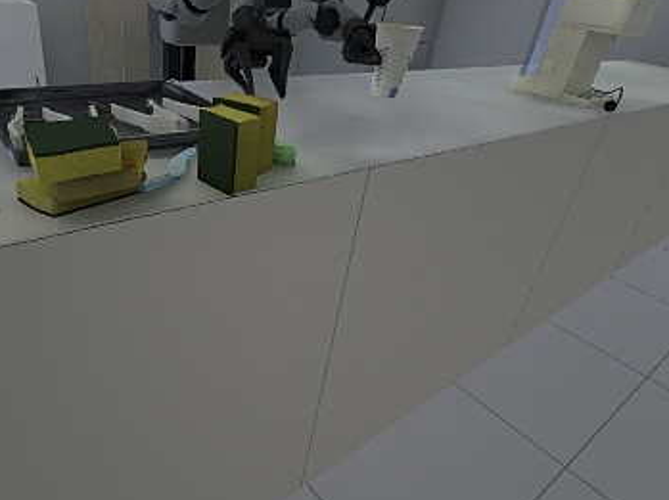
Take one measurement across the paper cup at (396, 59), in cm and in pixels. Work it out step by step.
Real size ≈ 13.2 cm
Edges: (393, 97), (399, 25)
Apparent size = sqrt((399 - 393)^2 + (97 - 25)^2) = 72 px
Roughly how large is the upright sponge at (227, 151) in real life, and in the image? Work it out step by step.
Real size ≈ 10.5 cm
Edges: (224, 193), (231, 107)
Apparent size = sqrt((231 - 224)^2 + (193 - 107)^2) = 86 px
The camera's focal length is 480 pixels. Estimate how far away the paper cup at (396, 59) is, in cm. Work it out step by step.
Depth = focal length * real size / apparent size = 480 * 13.2 / 72 = 88.0 cm
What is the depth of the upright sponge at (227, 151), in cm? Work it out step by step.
Depth = focal length * real size / apparent size = 480 * 10.5 / 86 = 58.6 cm
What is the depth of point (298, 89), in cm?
117.0
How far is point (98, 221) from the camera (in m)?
0.514
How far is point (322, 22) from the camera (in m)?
1.006
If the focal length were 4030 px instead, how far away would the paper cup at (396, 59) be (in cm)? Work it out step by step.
Depth = focal length * real size / apparent size = 4030 * 13.2 / 72 = 738.8 cm
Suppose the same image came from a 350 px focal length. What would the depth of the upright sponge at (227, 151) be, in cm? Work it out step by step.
Depth = focal length * real size / apparent size = 350 * 10.5 / 86 = 42.7 cm
